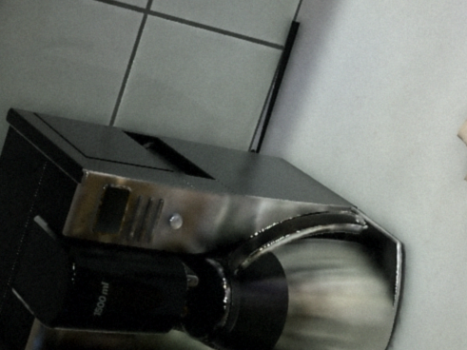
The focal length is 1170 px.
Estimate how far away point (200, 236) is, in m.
1.15
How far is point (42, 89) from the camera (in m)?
1.27
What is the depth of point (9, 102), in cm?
125.0
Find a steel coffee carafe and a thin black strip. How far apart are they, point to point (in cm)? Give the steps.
Steel coffee carafe: at (348, 311), depth ~ 118.7 cm
Thin black strip: at (286, 55), depth ~ 143.1 cm
Gap in the image plane ~ 30.1 cm
Depth gap = 143.1 - 118.7 = 24.4 cm
Straight-line distance = sqrt(gap in the image plane**2 + depth gap**2) = sqrt(30.1**2 + 24.4**2) = 38.7 cm
